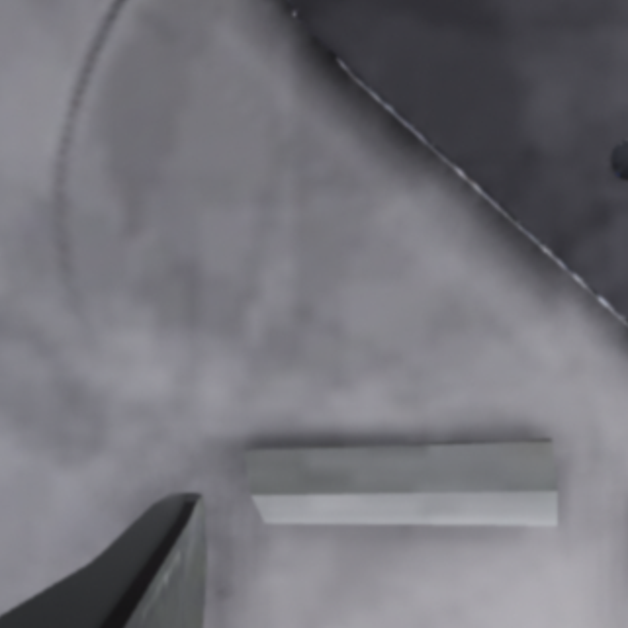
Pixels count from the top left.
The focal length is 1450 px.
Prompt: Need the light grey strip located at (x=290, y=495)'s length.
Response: 4.2 cm

